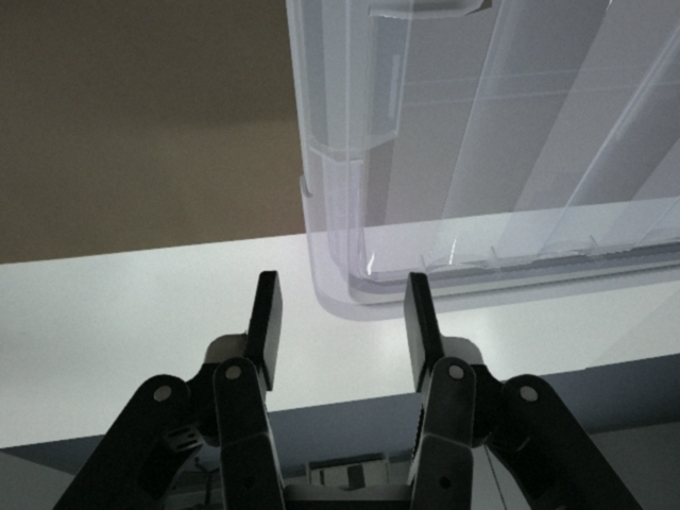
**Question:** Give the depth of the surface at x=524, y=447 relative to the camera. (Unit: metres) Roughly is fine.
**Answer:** The camera is 0.11 metres from the surface at x=524, y=447.

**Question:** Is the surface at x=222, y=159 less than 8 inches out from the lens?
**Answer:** nope

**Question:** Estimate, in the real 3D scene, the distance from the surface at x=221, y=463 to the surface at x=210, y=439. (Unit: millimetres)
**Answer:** That's roughly 21 millimetres.

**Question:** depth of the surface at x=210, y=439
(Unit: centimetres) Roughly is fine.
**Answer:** Close to 10 centimetres.

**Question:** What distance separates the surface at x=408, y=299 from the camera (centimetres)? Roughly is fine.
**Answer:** The depth is 14 centimetres.

